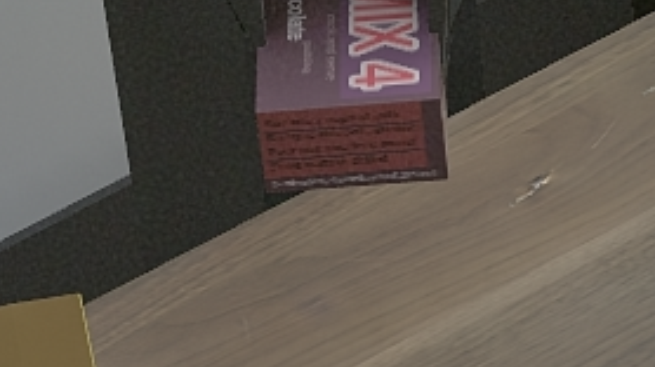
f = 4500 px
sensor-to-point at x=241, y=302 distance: 1.9 m
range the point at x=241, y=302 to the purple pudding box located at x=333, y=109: 0.3 m
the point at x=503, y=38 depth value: 3.3 m
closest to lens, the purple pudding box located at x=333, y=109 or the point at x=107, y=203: The purple pudding box located at x=333, y=109
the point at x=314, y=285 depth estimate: 1.9 m
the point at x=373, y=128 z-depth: 1.6 m
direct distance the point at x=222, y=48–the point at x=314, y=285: 0.4 m
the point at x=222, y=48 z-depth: 2.3 m
